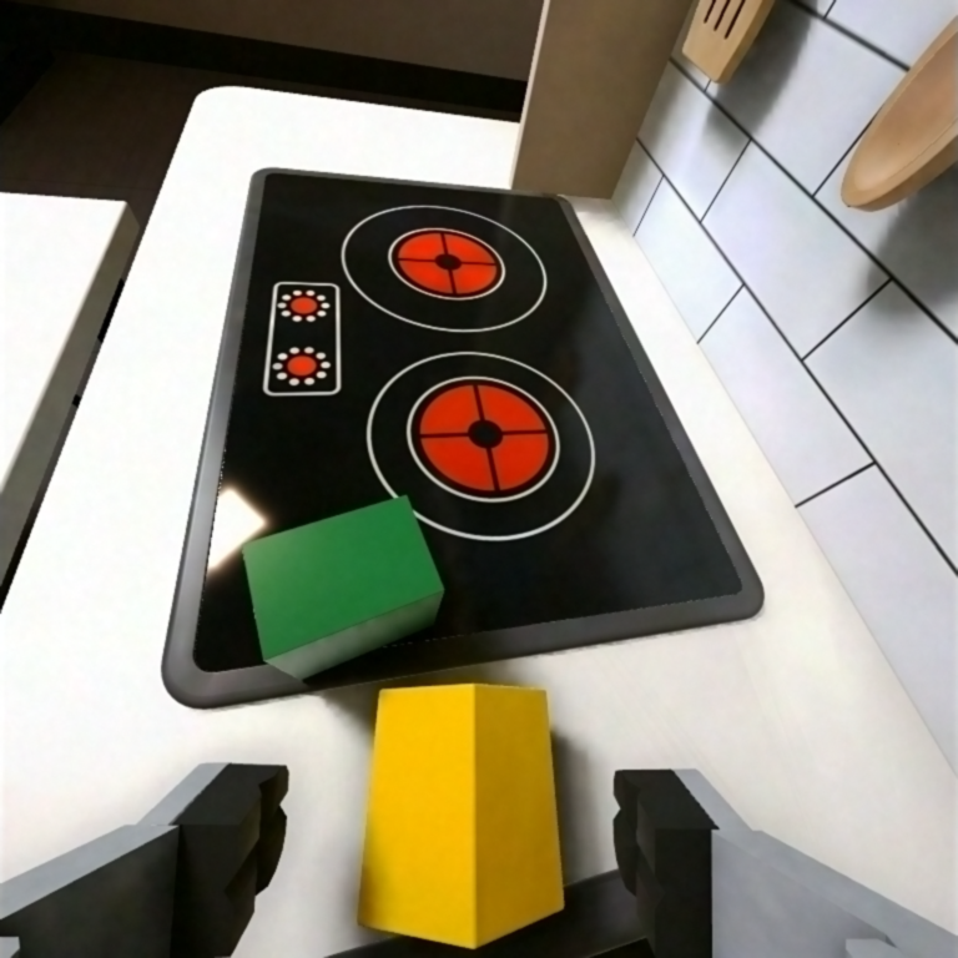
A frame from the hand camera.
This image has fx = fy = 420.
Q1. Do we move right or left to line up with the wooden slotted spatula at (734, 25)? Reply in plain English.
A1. The wooden slotted spatula at (734, 25) lies to the gripper's right.

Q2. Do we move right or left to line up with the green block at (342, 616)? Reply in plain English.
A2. The green block at (342, 616) lies to the gripper's left.

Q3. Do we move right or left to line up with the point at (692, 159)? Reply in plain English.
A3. The point at (692, 159) lies to the gripper's right.

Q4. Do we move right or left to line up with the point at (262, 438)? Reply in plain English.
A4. The point at (262, 438) lies to the gripper's left.

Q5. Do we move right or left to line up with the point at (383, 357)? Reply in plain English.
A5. The point at (383, 357) lies to the gripper's left.

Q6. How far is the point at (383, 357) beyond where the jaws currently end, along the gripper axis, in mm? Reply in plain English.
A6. Along the tool axis, the point at (383, 357) sits beyond the tool tip by 94 mm.

